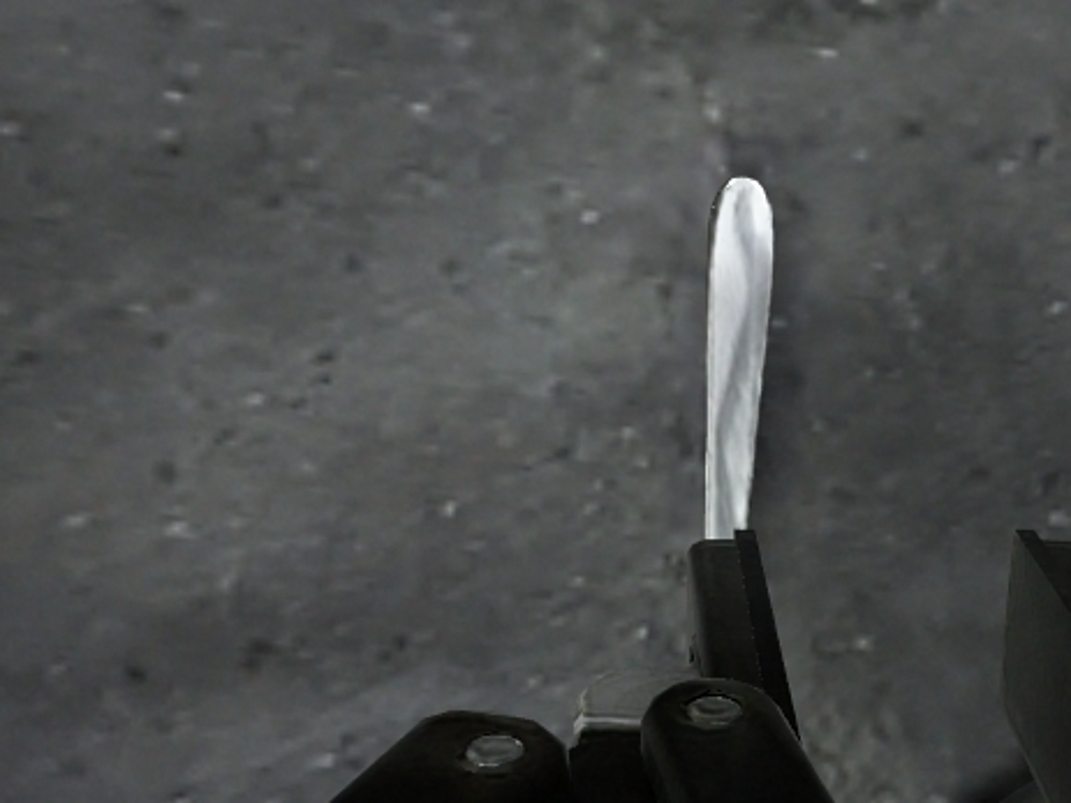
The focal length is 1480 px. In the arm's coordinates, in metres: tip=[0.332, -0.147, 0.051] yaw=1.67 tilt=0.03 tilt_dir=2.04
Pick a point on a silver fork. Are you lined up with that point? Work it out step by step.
Silver fork: pixel (748, 274)
Where the gripper would land: (758, 353)
Gap right in the picture ≈ -0.002 m
Gap up in the picture ≈ 0.015 m
Picture right, in the arm's axes = (cos(yaw), sin(yaw)) = (cos(1.67), sin(1.67)) = (-0.099, 0.995)
Picture up, in the arm's axes = (-sin(yaw), cos(yaw)) = (-0.995, -0.099)
Move = gap right · picture right + gap up · picture up = -0.002 · (-0.099, 0.995) + 0.015 · (-0.995, -0.099) = (-0.015, -0.003) m
New position = tip + move = (0.332, -0.147) + (-0.015, -0.003) = (0.317, -0.150) m
Length of the move = √((-0.015)² + (-0.003)²) = 0.015 m
Lined up (within 0.02 m)? 0.015 < 0.02, so yes
